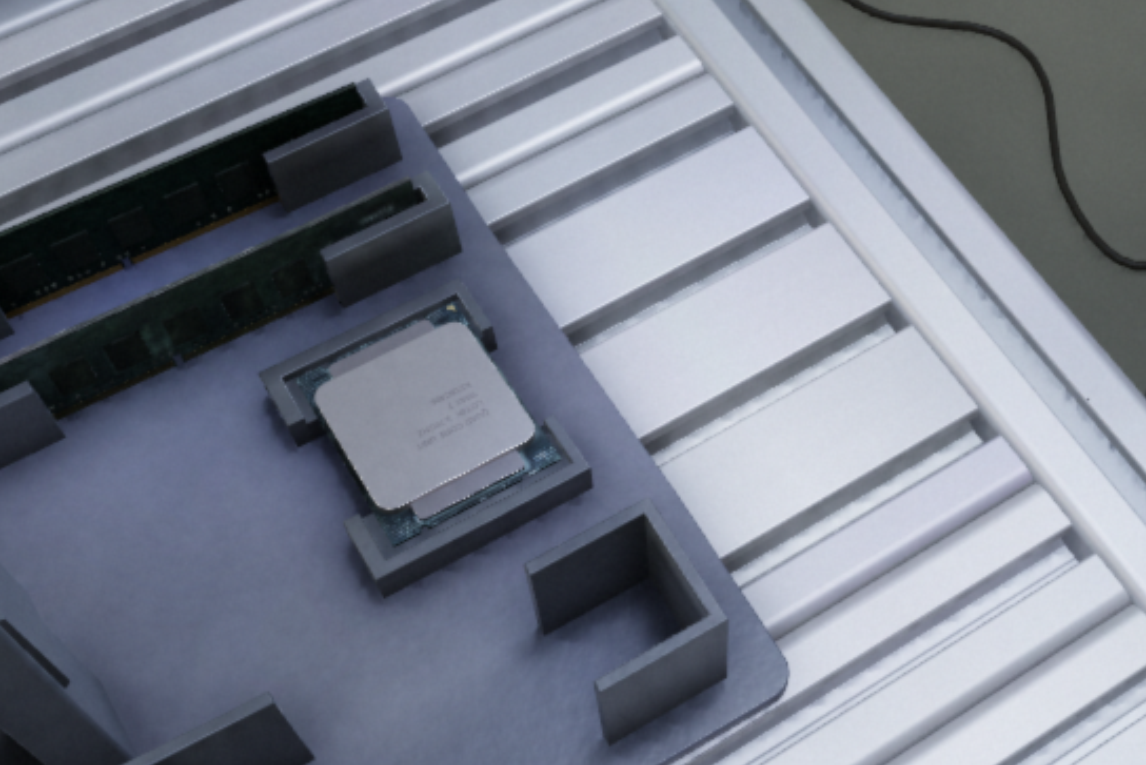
- Is the silver processor chip more than 3 in in width? (Y/N)
- N
- i need the depth for the silver processor chip
- Roughly 16.5 in
- What depth would a depth sensor at the camera report for the green memory stick @ x=251, y=277?
- Roughly 16.8 in
